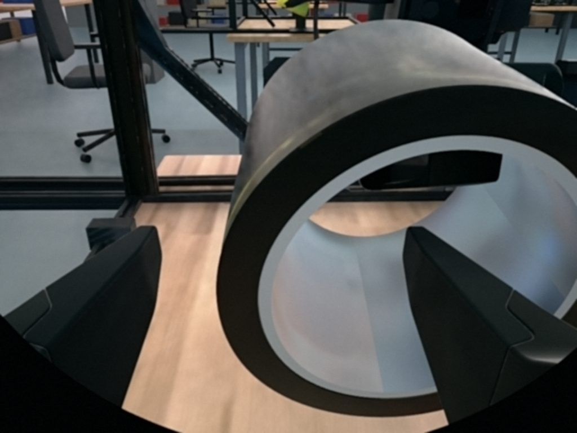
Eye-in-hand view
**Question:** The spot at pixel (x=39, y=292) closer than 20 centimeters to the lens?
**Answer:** yes

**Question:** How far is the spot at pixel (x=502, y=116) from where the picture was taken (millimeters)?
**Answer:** 96 millimeters

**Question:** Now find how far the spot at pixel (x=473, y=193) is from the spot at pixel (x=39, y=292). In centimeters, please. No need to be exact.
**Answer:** 15 centimeters

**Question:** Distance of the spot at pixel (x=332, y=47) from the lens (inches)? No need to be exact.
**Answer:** 6 inches

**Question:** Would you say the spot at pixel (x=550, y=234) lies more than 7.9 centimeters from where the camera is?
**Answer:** yes

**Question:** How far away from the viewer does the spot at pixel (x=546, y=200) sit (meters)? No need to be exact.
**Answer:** 0.13 meters

